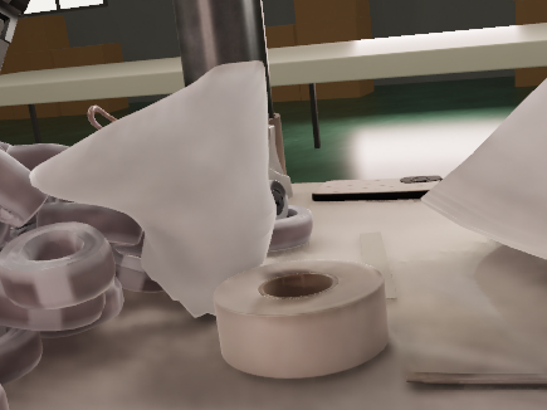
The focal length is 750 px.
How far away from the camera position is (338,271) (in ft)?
1.80

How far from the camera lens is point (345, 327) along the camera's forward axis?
1.562 ft

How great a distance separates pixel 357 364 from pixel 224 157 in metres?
0.17

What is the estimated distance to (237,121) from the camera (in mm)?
531

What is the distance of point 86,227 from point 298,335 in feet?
0.60

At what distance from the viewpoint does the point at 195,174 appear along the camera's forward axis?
20.55 inches

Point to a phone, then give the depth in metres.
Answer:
(335, 193), 0.938 metres

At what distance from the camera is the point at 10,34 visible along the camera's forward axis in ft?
2.88

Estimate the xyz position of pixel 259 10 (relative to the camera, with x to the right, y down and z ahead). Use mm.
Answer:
(-21, -295, 1176)

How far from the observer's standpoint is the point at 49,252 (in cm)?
54.9

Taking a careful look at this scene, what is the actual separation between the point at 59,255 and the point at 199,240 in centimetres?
10.2

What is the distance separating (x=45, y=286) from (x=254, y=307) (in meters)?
0.14

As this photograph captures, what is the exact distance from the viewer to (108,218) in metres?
0.60

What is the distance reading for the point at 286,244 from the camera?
75.4 centimetres

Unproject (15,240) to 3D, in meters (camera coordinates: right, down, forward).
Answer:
(-0.185, 0.026, 0.543)
